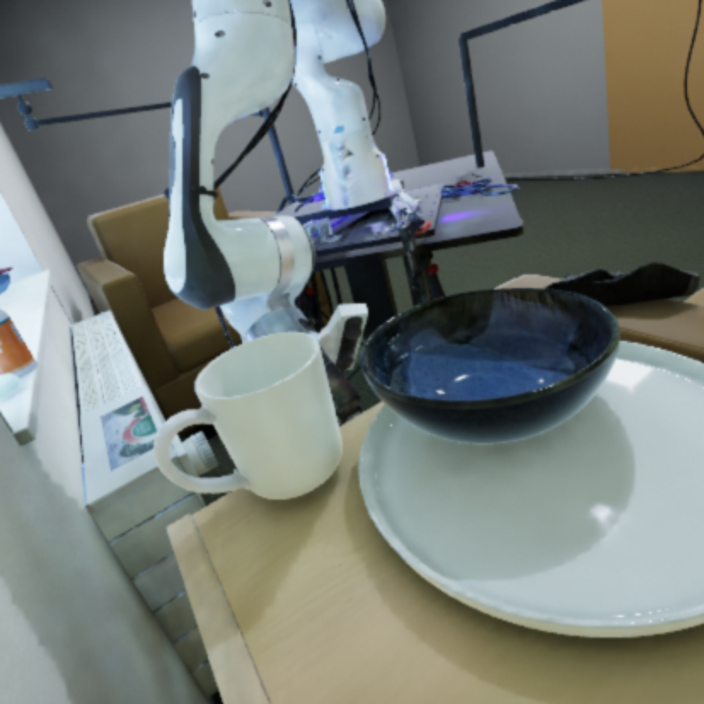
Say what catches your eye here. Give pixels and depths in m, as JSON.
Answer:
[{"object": "white mug", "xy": [266, 398], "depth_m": 0.307}, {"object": "dark blue bowl", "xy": [491, 362], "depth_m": 0.418}, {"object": "crumpled black cloth", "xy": [660, 276], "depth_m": 0.527}]

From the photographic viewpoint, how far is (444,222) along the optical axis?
0.938m

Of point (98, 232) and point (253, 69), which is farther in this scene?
point (98, 232)

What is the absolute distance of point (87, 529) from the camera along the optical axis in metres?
0.605

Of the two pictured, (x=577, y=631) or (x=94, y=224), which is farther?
(x=94, y=224)

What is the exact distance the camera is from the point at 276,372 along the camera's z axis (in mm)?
396

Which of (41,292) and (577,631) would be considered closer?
(577,631)

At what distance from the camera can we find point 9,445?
1.537ft

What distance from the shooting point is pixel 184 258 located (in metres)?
0.496

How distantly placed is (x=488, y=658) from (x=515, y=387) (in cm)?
19.9

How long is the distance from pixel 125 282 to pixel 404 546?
4.804 feet

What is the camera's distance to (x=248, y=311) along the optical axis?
0.609 meters

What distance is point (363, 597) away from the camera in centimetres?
28.1

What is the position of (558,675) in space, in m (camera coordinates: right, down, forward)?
(0.091, 0.141, 0.223)

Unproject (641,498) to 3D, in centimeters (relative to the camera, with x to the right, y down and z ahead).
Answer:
(16.4, 8.1, 27.5)

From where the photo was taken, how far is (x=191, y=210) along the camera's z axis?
1.608 feet

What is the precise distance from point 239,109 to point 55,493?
46.9cm

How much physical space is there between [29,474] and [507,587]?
0.465 m
